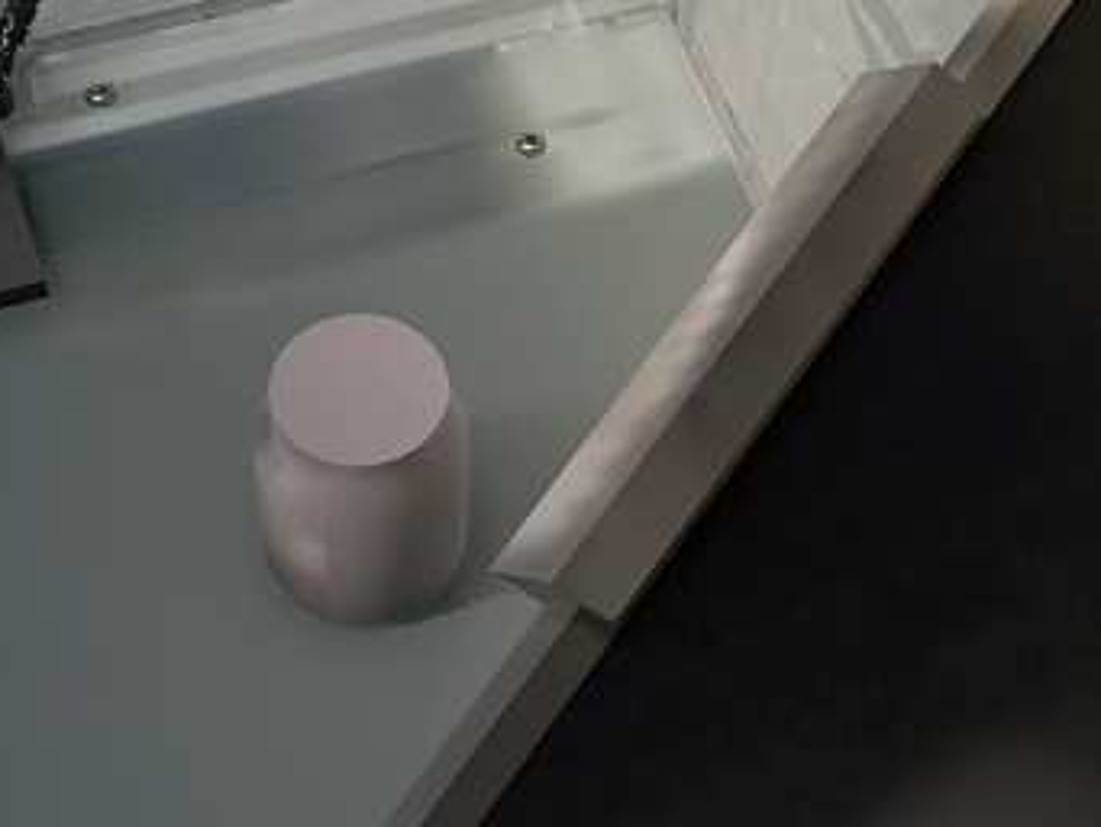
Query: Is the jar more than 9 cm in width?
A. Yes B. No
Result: B
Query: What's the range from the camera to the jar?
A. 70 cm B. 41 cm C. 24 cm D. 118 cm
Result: A
